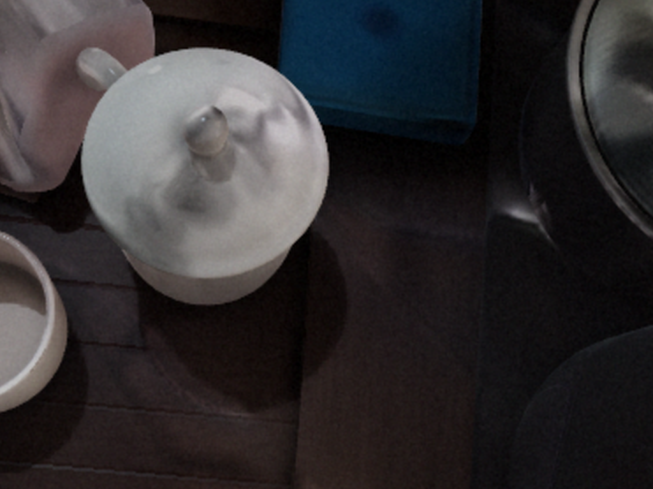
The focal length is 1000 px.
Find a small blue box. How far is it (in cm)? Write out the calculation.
Pixel: (338, 18)
Endpoints: (280, 25), (480, 53)
Size in the image = √((480 − 280)² + (53 − 25)²) = 202 px
Physical size ≈ 9.6 cm
Depth = focal length × physical size / size in the image = 1000 × 9.6 / 202 = 47.5 cm
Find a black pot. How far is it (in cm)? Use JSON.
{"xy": [648, 379], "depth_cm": 35.5}
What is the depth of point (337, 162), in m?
0.490
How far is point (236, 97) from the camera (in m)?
0.380
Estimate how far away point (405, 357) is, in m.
0.471
